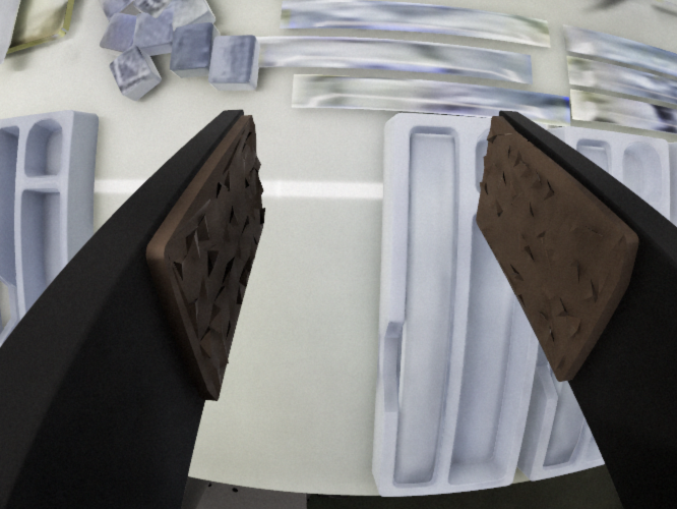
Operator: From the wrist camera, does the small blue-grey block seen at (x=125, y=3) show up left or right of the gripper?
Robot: Left
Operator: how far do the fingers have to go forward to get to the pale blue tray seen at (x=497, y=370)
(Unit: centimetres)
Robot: 7.6 cm
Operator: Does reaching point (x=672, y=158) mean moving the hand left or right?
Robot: Right
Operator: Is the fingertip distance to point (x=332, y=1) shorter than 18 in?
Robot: Yes
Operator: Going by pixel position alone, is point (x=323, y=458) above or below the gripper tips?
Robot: Below
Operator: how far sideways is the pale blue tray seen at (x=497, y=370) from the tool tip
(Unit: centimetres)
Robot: Right by 9.3 cm
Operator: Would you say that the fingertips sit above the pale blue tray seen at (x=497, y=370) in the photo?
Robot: Yes
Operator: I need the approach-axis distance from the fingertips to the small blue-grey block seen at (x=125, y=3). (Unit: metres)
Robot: 0.193 m
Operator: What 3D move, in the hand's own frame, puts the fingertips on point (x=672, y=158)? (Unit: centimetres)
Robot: Right by 23.0 cm, down by 4.4 cm, forward by 12.8 cm
